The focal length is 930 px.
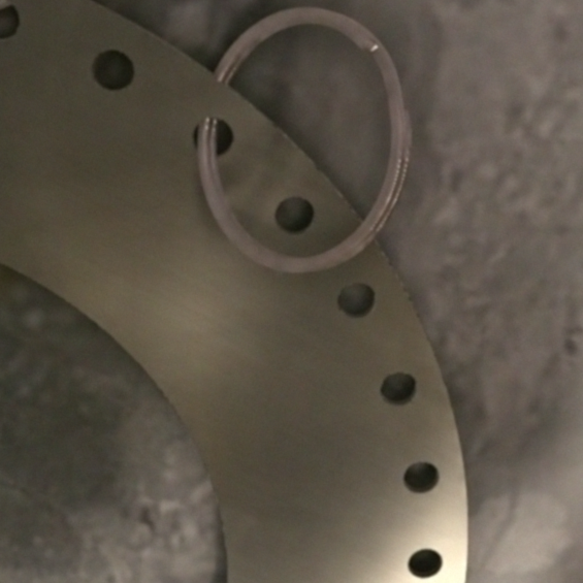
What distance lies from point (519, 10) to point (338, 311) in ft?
0.115

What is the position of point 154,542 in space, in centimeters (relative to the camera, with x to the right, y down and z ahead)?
(-1.6, 2.9, 11.1)

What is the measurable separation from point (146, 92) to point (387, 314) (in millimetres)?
34

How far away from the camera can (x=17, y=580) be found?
0.372 feet

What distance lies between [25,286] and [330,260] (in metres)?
0.036

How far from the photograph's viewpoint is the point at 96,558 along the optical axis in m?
0.112

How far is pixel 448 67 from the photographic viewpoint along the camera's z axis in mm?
89

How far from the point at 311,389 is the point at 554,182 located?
33 millimetres

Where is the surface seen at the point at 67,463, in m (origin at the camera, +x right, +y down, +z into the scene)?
(-0.025, 0.019, 0.107)

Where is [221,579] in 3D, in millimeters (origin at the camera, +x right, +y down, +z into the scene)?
(-8, 34, 113)

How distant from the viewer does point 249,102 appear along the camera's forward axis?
88mm

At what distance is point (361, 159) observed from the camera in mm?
92

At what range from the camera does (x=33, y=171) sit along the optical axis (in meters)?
0.089

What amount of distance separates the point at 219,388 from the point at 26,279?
23 mm

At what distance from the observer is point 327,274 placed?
0.095 m

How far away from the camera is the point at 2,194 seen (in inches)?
3.54

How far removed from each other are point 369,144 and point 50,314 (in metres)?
0.038

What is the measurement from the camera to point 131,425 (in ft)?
0.344
